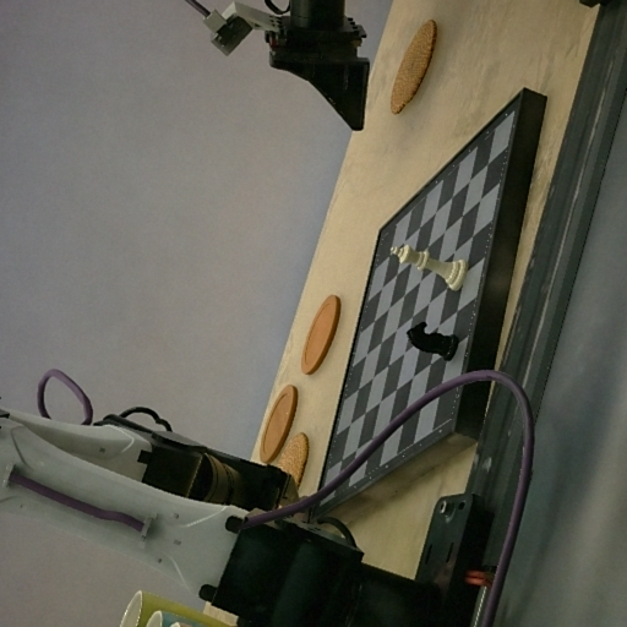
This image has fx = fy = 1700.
Question: How far does the light brown wooden coaster located at (315,358) lie from the point of view of this shot? Answer in a sentence.
Answer: The light brown wooden coaster located at (315,358) is at a depth of 6.0 feet.

Question: How far does the point at (114,65) lie from the point of view of this shot? Answer in a sentence.
Answer: The point at (114,65) is at a depth of 6.6 feet.

Question: How far does the point at (588,432) lie from the point of view of this shot? Answer in a sentence.
Answer: The point at (588,432) is at a depth of 3.6 feet.

